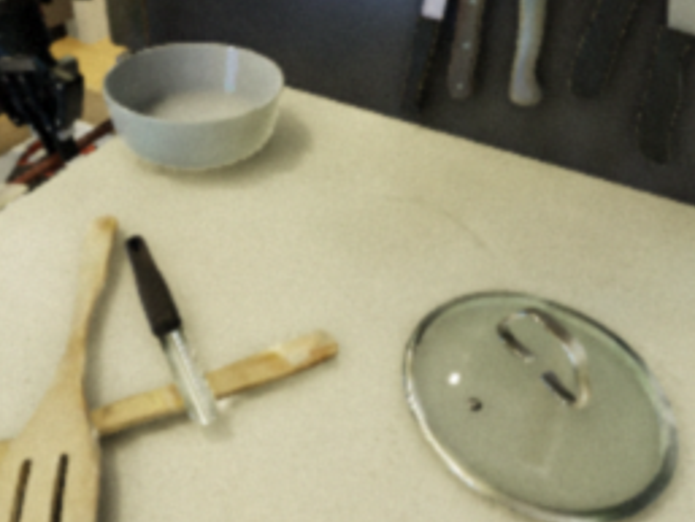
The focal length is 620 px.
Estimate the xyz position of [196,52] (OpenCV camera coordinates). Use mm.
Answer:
(-172, -241, 662)

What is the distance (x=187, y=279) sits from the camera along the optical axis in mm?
493

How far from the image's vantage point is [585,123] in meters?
0.63

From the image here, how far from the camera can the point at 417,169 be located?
637 millimetres

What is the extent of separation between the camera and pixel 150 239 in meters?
0.52

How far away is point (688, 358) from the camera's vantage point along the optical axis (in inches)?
19.16

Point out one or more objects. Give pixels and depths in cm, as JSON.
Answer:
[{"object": "grey bowl", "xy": [171, 98], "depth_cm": 67.5}, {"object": "clear glass lid", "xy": [547, 407], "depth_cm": 41.3}]

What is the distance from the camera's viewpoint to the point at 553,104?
62.7 centimetres

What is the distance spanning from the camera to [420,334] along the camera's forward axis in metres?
0.47

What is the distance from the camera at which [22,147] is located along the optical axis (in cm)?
79.0
